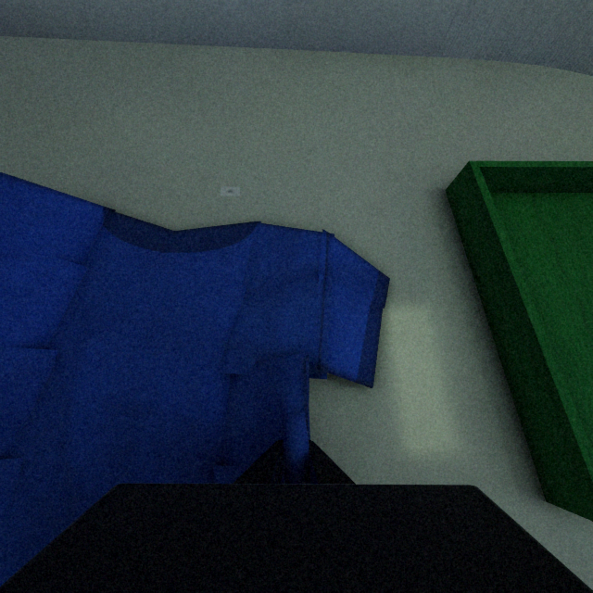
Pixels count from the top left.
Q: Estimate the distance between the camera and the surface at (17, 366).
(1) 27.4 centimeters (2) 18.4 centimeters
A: (2) 18.4 centimeters
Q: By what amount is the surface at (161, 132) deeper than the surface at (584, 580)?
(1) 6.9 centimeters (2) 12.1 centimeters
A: (2) 12.1 centimeters
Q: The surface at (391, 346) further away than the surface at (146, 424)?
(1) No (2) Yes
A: (2) Yes
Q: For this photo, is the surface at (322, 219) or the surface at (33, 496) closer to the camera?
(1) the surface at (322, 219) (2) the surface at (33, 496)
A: (2) the surface at (33, 496)
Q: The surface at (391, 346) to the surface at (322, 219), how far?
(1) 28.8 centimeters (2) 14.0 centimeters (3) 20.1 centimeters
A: (2) 14.0 centimeters
